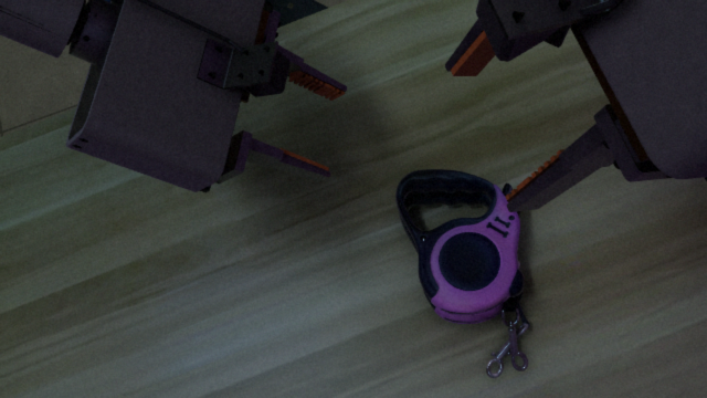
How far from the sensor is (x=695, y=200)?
2.162 ft

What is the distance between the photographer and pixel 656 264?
64.4 centimetres

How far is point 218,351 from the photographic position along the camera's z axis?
667 millimetres

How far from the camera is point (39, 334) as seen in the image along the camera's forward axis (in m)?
0.694

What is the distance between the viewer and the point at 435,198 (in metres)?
0.667

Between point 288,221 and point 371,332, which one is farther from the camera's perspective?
point 288,221

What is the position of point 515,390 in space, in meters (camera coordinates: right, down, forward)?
(0.132, 0.157, 0.623)

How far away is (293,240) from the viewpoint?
2.278ft

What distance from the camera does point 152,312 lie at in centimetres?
68.8

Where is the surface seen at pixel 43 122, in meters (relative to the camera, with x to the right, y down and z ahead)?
(-0.315, -0.078, 0.775)

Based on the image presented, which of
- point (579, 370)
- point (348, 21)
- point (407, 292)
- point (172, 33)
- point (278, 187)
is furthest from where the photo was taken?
point (348, 21)

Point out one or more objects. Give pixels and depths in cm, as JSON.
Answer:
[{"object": "pink retractable leash", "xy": [477, 275], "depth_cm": 59.8}]

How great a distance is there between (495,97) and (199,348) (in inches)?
13.99

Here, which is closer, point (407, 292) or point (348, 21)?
point (407, 292)

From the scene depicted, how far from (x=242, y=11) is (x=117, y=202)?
0.320 metres

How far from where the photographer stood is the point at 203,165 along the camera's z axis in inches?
17.64

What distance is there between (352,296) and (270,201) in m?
0.121

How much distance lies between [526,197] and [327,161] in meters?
0.424
